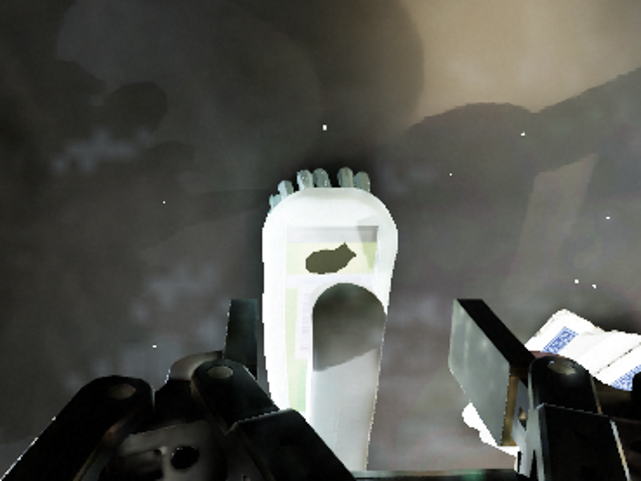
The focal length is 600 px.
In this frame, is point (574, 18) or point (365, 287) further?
point (574, 18)

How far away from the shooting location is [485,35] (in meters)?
0.183

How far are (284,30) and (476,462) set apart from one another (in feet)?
0.674

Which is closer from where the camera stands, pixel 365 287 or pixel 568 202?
pixel 365 287

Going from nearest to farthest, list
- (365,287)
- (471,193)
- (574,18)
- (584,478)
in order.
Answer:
(584,478) → (365,287) → (574,18) → (471,193)

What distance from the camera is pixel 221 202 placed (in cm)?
19.9

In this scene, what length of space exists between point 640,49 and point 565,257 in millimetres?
75

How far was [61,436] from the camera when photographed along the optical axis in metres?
0.097

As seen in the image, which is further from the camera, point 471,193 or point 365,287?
point 471,193

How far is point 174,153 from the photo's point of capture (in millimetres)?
189

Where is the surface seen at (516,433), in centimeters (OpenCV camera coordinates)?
(4.2, 4.2, 13.5)

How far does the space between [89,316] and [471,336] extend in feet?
0.444

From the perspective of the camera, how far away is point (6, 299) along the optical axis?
206mm

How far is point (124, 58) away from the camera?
17.3 centimetres

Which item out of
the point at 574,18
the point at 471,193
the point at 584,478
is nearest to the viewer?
the point at 584,478

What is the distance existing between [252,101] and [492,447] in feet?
0.611

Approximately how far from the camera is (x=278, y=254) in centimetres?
17.7

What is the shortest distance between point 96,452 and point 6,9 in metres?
0.131

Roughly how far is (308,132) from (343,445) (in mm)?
94

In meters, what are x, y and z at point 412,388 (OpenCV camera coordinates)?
(0.037, 0.060, 0.249)

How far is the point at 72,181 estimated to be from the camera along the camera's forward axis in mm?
189

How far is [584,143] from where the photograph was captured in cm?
20.5

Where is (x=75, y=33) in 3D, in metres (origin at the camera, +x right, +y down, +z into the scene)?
(-0.071, -0.060, 0.168)
